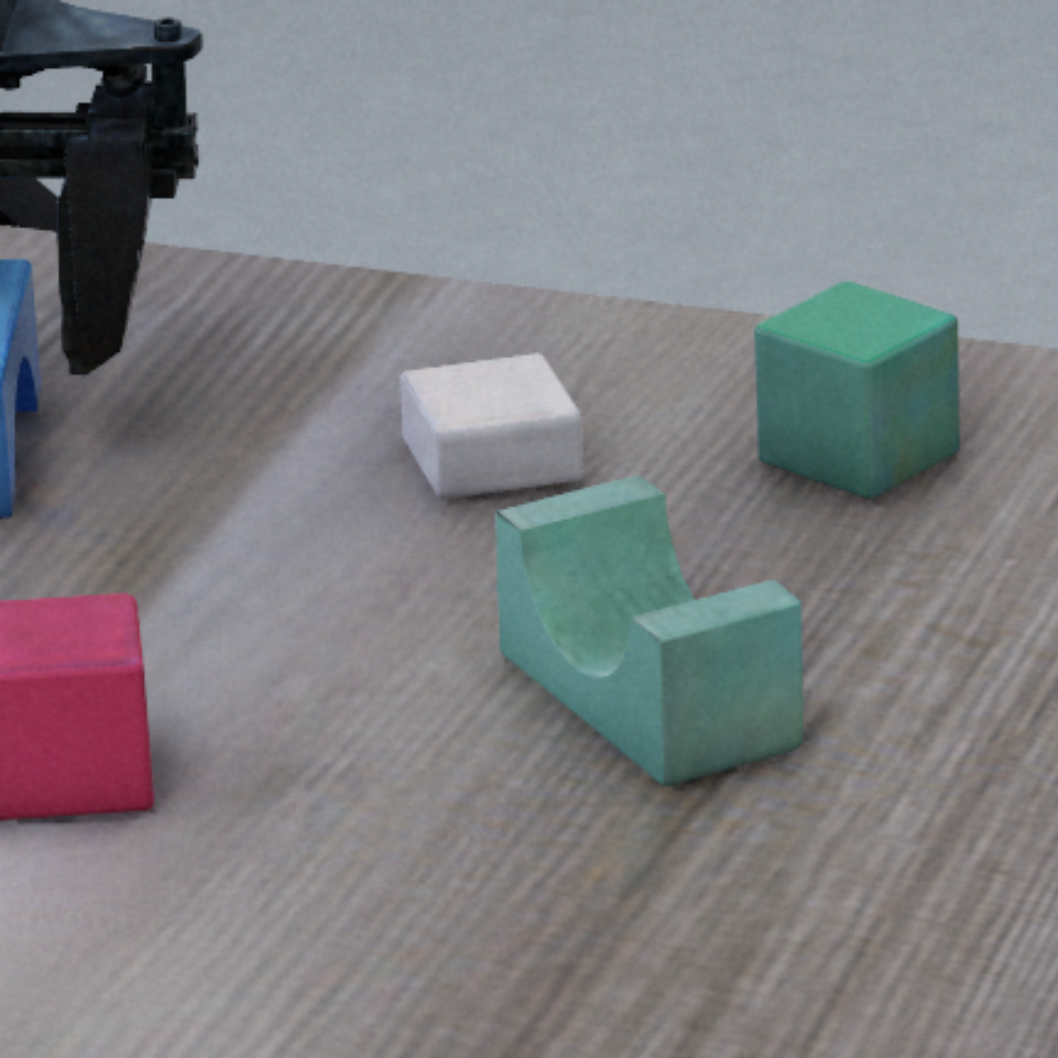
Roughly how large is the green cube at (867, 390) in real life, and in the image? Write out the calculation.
Real size: about 4.0 cm
Edge pixels: (757, 390), (959, 390)
Size in pixels = 959 - 757 = 202 px
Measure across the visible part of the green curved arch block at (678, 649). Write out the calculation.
Real size: about 7.2 cm
Edge pixels: (507, 509), (797, 747)
Size in pixels = sqrt((797 - 507)^2 + (747 - 509)^2) = 375 px
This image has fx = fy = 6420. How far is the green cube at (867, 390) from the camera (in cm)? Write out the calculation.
Distance from the camera = focal length * real size / size in pixels = 6420 * 4.0 / 202 = 127.1 cm
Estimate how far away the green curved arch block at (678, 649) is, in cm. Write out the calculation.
Distance from the camera = focal length * real size / size in pixels = 6420 * 7.2 / 375 = 123.3 cm
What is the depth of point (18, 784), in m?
1.123
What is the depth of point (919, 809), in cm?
113.1
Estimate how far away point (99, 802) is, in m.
1.127
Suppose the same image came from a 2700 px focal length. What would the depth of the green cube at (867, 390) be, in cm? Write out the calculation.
Distance from the camera = focal length * real size / size in pixels = 2700 * 4.0 / 202 = 53.5 cm
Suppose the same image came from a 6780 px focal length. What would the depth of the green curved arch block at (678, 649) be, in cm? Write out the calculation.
Distance from the camera = focal length * real size / size in pixels = 6780 * 7.2 / 375 = 130.2 cm
